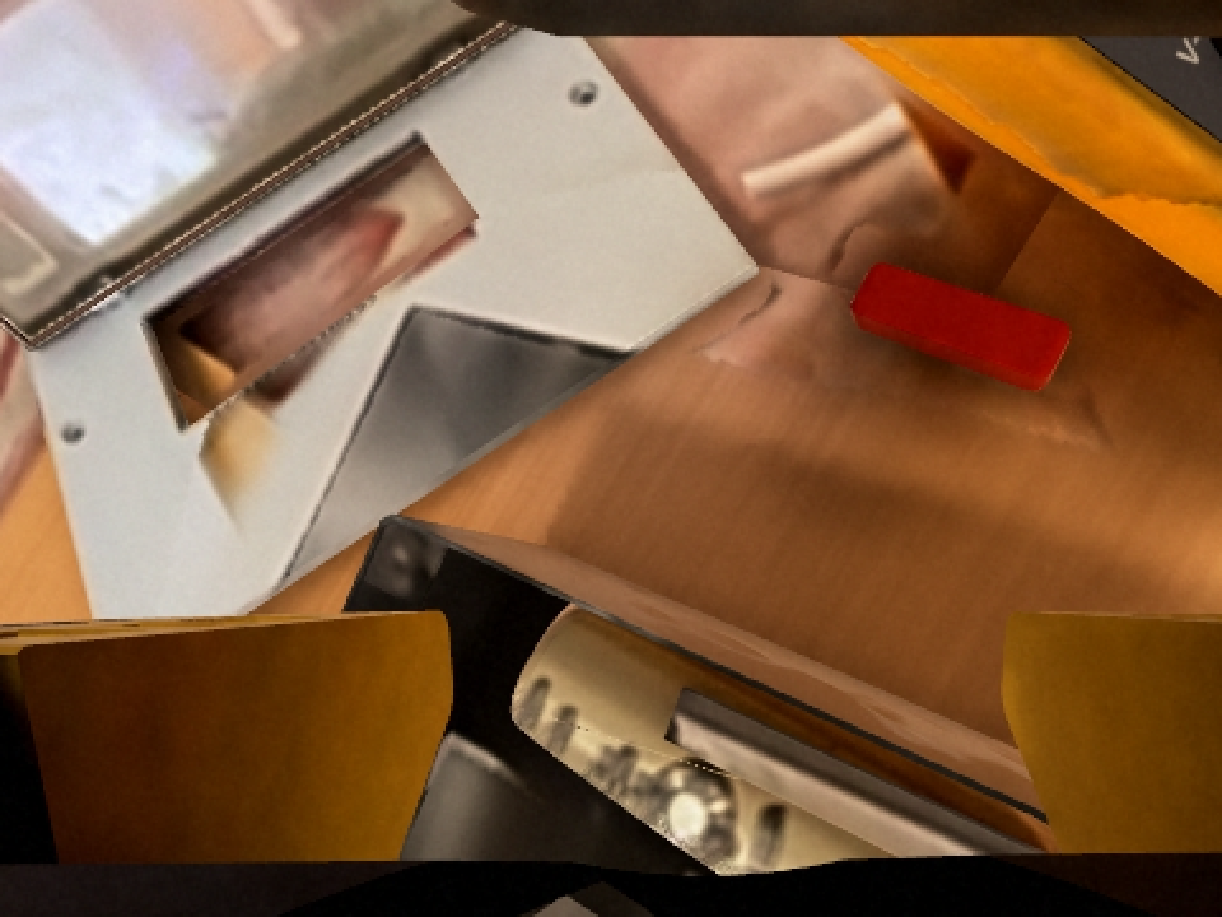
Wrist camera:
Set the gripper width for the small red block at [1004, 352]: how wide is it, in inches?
0.7 inches

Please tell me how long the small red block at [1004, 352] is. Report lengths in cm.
5.3 centimetres

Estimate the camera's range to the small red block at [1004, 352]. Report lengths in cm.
17.3 centimetres

